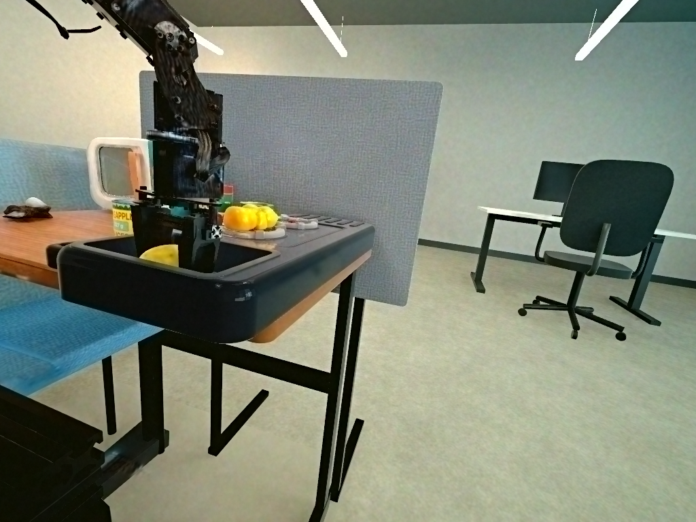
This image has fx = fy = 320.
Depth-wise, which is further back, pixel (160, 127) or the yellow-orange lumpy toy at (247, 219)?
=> the yellow-orange lumpy toy at (247, 219)
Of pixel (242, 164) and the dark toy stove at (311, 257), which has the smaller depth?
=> the dark toy stove at (311, 257)
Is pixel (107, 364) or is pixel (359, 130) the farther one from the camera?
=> pixel (107, 364)
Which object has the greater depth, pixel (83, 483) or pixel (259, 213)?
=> pixel (259, 213)
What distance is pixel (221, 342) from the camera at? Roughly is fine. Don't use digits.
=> twenty-two centimetres
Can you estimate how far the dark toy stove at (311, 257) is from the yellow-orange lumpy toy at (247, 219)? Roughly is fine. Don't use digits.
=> ten centimetres
